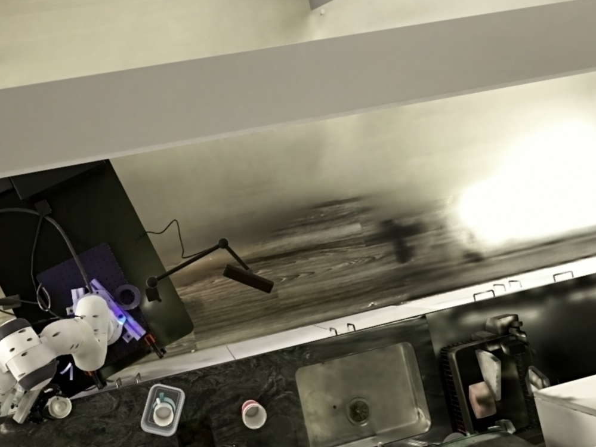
Q: What is the distance between the camera and the cup at (250,410) in meters? Return JSON.
A: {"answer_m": 2.41}
Q: What is the distance between the camera and the spot at pixel (438,53) in meters? Return JSON.
A: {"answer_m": 1.15}
Q: What is the distance between the camera and the spot at pixel (400,417) in meters? Return JSON.
A: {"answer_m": 2.67}
Q: What is the distance between the camera and the black dish rack at (477,398) in meters? Return JSON.
A: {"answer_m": 2.38}
